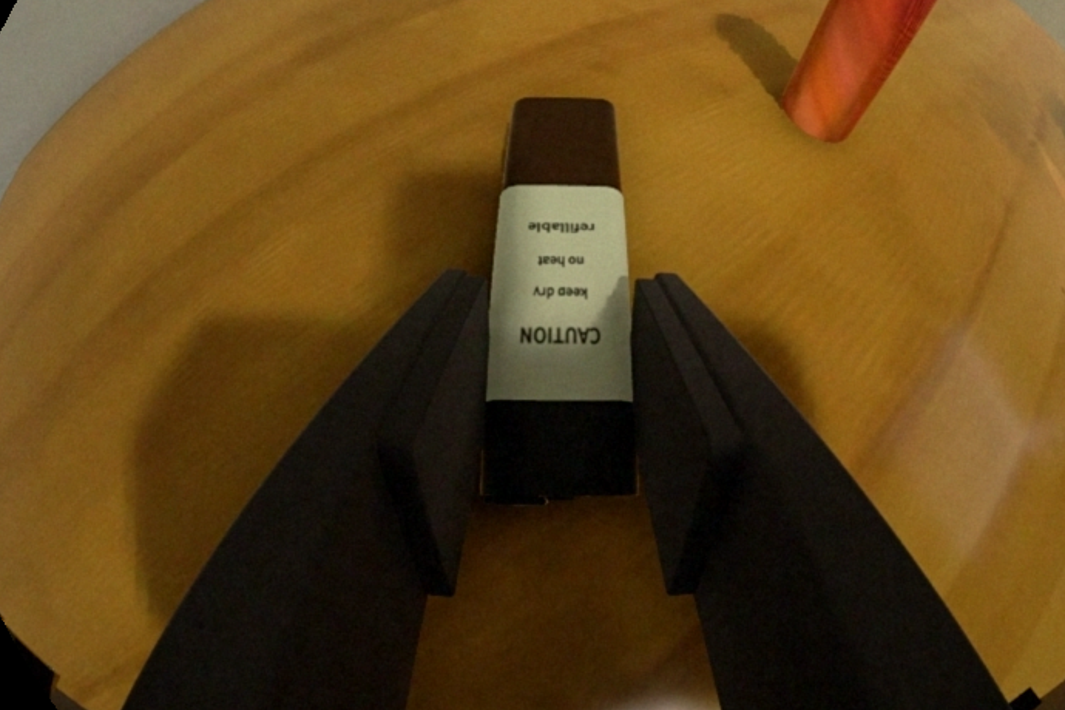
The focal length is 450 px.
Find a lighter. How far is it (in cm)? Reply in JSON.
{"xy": [587, 449], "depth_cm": 6.5}
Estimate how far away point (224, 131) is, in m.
0.109
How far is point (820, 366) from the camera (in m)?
0.091
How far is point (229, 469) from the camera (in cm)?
7.3
